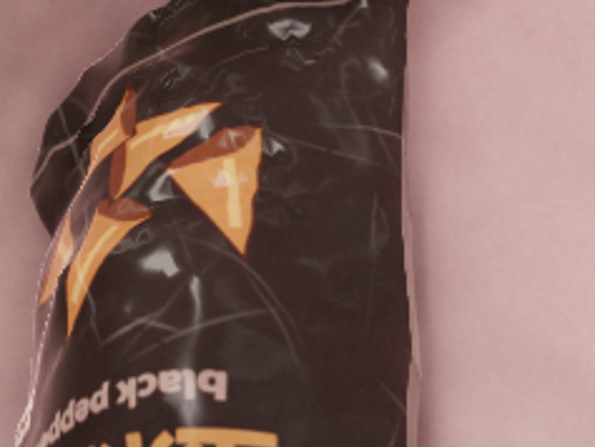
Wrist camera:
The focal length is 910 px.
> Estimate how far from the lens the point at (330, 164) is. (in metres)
I'd say 0.171 metres.
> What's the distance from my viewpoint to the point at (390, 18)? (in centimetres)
18.3 centimetres or so.
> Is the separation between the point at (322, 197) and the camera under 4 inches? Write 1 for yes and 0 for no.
0
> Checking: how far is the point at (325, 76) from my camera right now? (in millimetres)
Depth: 178 millimetres.
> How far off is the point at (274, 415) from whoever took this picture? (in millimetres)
Around 156 millimetres.
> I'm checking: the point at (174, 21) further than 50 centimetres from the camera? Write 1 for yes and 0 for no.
0
